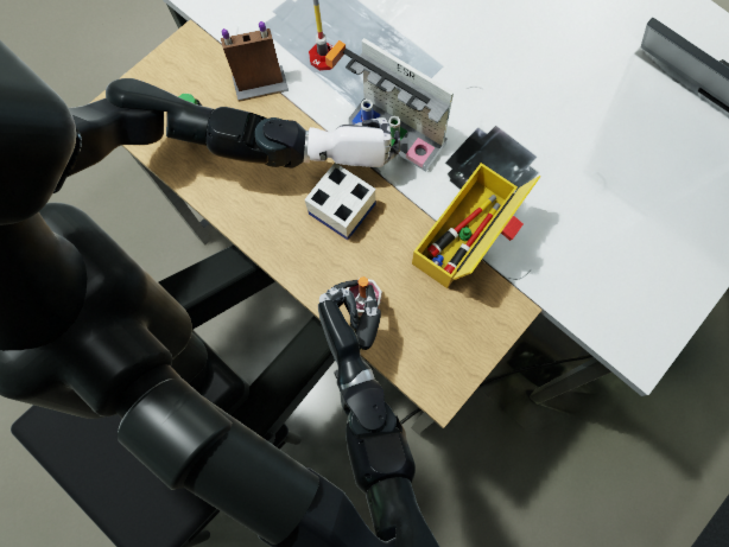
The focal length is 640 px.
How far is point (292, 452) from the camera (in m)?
1.778
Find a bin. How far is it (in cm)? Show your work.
Location: (486, 180)
Endpoints: (436, 281), (510, 182)
Apparent size = √((510 − 436)² + (281 − 182)²) = 124 px
Real size ≈ 22.5 cm
Depth = focal length × real size / apparent size = 640 × 22.5 / 124 = 116.1 cm
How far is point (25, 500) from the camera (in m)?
1.702
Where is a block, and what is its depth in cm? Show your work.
Location: (327, 203)
Endpoints: (324, 225), (356, 176)
Apparent size = √((356 − 324)² + (225 − 176)²) = 59 px
Real size ≈ 10.9 cm
Depth = focal length × real size / apparent size = 640 × 10.9 / 59 = 118.2 cm
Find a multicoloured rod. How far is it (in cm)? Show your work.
Location: (444, 239)
Endpoints: (428, 254), (496, 195)
Apparent size = √((496 − 428)² + (254 − 195)²) = 90 px
Real size ≈ 17.4 cm
Depth = focal length × real size / apparent size = 640 × 17.4 / 90 = 123.7 cm
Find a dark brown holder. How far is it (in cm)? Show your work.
Location: (262, 70)
Endpoints: (231, 71), (277, 58)
Apparent size = √((277 − 231)² + (71 − 58)²) = 48 px
Real size ≈ 8.9 cm
Depth = focal length × real size / apparent size = 640 × 8.9 / 48 = 118.7 cm
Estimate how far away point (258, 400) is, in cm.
125.4
